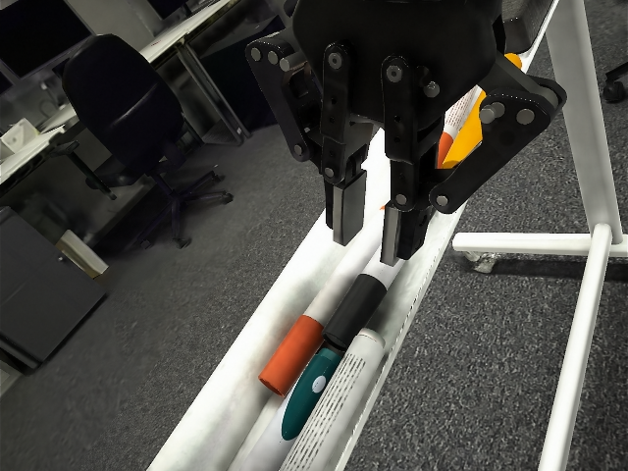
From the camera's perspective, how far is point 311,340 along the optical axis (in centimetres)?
25.1

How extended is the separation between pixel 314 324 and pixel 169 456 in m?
0.097

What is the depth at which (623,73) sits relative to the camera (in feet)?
4.672

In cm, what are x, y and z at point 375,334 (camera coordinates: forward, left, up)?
(22.8, -3.1, -4.9)

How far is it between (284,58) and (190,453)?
19.2 cm

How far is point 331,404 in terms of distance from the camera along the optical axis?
8.22 inches

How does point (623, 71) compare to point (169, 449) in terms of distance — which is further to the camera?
point (623, 71)

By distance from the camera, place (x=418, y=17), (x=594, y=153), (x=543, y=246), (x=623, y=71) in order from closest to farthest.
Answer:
(x=418, y=17) < (x=594, y=153) < (x=543, y=246) < (x=623, y=71)

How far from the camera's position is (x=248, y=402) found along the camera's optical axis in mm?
250

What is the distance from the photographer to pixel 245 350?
0.256 m

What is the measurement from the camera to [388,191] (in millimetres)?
348

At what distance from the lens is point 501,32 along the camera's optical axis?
0.158 meters

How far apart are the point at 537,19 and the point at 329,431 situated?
394 millimetres

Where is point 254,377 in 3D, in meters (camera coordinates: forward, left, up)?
(0.253, 0.033, -0.078)

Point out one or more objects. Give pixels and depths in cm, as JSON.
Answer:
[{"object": "white marker", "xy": [360, 372], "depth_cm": 21.7}]

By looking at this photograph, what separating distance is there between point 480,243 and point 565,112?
0.436 metres

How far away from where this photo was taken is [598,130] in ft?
2.724

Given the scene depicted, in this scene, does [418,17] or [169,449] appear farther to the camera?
[169,449]
